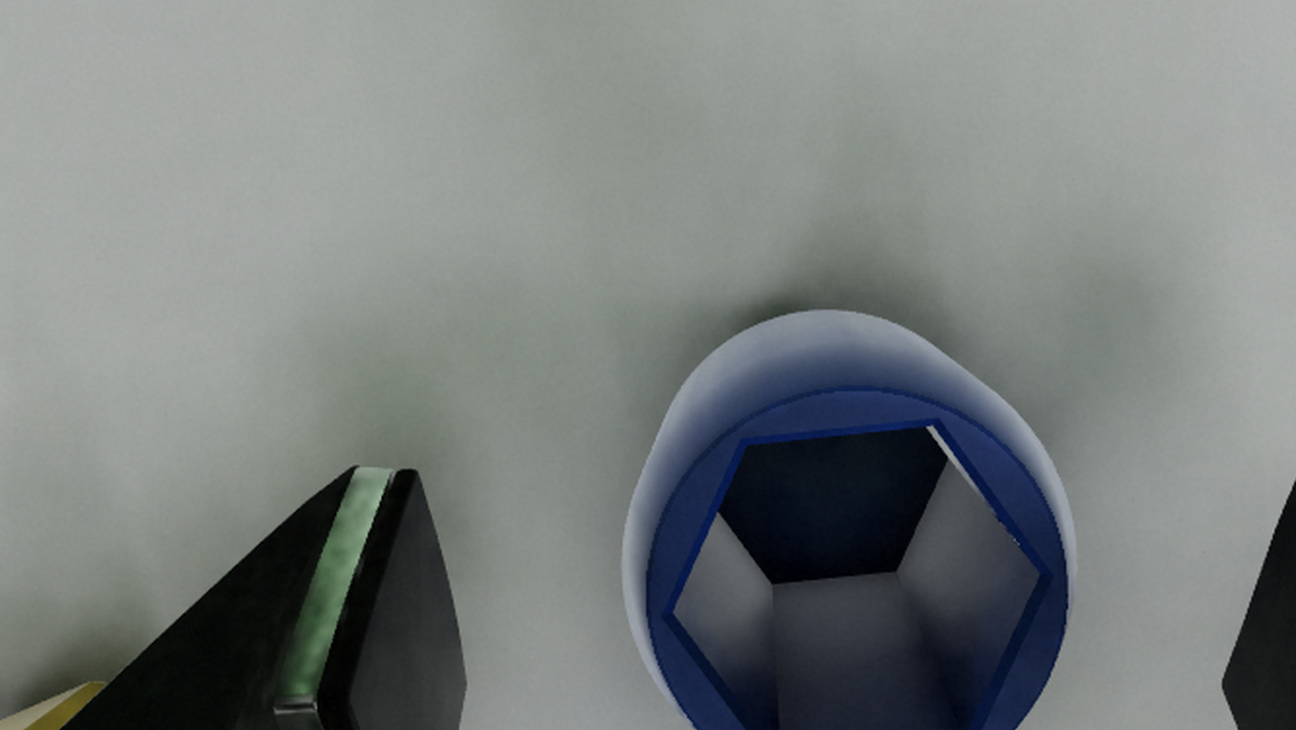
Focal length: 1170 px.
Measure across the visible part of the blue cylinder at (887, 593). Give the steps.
Actual span: about 4.0 cm
Opposite edges: (661, 424), (1034, 704)
Span in pixels = sqrt((1034 - 661)^2 + (704 - 424)^2) = 466 px
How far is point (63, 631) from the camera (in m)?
0.149
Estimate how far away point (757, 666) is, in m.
0.114
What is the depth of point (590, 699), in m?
0.149
